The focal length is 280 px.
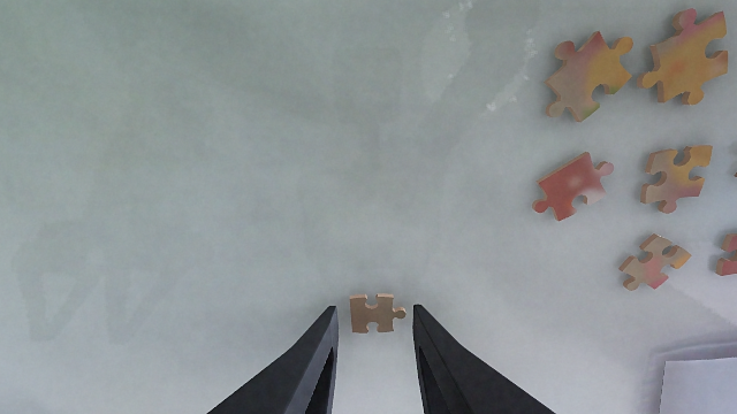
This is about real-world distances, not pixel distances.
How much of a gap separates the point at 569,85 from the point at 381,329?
0.107 metres

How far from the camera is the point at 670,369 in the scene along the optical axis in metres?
0.124

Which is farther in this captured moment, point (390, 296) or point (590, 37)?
point (390, 296)

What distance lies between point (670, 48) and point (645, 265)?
0.074 metres

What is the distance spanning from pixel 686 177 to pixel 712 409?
0.119 meters

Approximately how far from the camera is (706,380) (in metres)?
0.123

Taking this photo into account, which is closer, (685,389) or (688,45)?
(688,45)

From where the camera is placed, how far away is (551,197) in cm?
9.6

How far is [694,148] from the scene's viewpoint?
0.297ft

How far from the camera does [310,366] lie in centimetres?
6.9

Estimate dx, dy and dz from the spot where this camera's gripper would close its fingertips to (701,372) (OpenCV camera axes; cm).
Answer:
(14.1, 2.7, 1.0)

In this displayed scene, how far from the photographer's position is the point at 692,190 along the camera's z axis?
0.313 ft

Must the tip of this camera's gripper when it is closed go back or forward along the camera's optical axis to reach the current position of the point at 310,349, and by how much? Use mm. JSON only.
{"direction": "back", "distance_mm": 37}

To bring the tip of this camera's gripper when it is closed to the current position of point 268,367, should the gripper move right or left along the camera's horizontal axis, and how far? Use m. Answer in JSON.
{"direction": "left", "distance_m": 0.026}

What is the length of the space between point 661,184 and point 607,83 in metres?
0.042

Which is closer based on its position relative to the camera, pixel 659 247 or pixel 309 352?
pixel 309 352

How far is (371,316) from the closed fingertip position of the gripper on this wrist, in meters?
0.003

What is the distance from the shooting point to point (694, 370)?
122 millimetres

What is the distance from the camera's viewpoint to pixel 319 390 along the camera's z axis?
91 millimetres

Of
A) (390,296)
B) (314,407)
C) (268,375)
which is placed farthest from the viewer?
(390,296)

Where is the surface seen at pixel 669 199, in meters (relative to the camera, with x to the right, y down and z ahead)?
(0.103, -0.003, 0.097)

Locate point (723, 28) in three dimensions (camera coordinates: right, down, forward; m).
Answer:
(0.098, -0.049, 0.078)

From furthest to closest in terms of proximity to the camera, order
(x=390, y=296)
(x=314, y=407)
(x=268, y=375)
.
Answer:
1. (x=390, y=296)
2. (x=314, y=407)
3. (x=268, y=375)

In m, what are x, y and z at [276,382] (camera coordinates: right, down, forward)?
(-0.020, 0.038, 0.061)

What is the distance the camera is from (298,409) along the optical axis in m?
0.060
